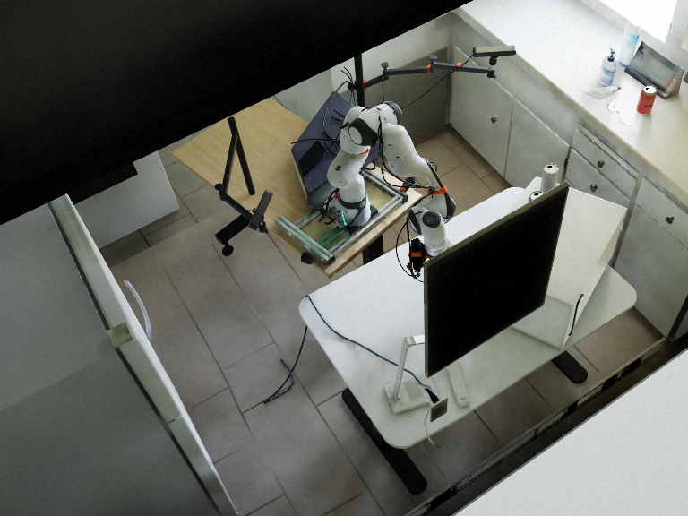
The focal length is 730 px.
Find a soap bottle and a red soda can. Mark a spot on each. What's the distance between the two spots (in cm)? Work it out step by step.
Soap bottle: pixel (608, 60), depth ≈ 330.3 cm
Red soda can: pixel (648, 99), depth ≈ 317.7 cm
Difference in the image plane ≈ 24.2 cm
Depth difference = 330.3 − 317.7 = 12.6 cm
Straight-line distance = √(difference in the image plane² + depth difference²) = √(24.2² + 12.6²) = 27.3 cm
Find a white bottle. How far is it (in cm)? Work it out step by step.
Position in the image: (631, 33)
Opposite edges: (623, 67), (635, 18)
Span in the image = √((635 − 623)² + (67 − 18)²) = 50 px
True span ≈ 23.2 cm
Depth = focal length × true span / span in the image = 730 × 23.2 / 50 = 338.7 cm
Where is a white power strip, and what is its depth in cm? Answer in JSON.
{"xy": [460, 395], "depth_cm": 268.5}
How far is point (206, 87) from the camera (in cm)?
110.1
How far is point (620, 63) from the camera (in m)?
3.46
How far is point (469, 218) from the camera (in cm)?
324.4
